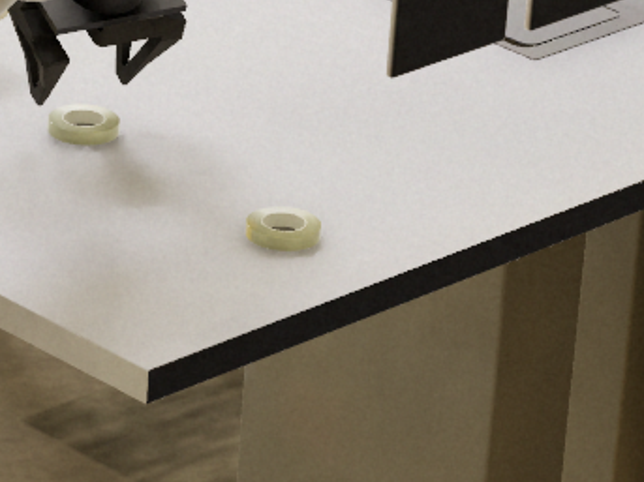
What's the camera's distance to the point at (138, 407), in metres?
4.43m.
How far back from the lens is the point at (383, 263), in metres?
3.09m.
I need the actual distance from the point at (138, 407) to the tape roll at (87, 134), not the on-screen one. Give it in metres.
1.22m.
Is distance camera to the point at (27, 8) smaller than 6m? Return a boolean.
True
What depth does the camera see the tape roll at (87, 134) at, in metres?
3.23m.
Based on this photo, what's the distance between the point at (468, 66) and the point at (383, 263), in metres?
0.37m.
